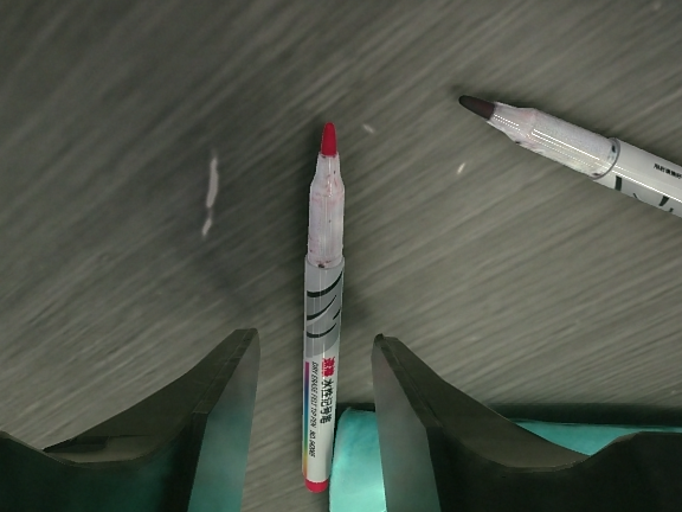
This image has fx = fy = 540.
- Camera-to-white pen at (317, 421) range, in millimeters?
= 167
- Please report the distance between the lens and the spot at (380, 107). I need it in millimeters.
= 120
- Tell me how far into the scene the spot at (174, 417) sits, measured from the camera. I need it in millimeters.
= 82
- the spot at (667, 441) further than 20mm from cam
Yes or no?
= yes
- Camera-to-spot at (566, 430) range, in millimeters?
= 173
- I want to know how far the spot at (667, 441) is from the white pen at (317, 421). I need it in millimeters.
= 140
